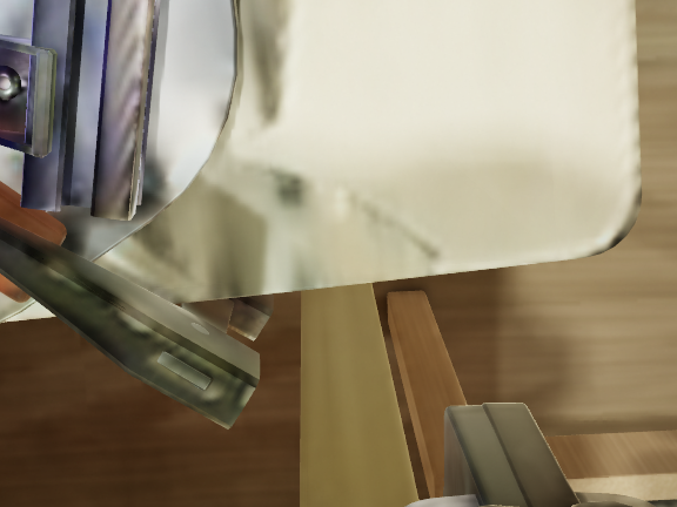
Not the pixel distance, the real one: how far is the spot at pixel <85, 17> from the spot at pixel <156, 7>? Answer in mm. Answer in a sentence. A string stretched from the spot at pixel <85, 17> to the spot at pixel <156, 7> would measure 21mm.
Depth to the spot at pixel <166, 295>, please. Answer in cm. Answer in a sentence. The distance from the camera to the spot at pixel <166, 295> is 33cm.
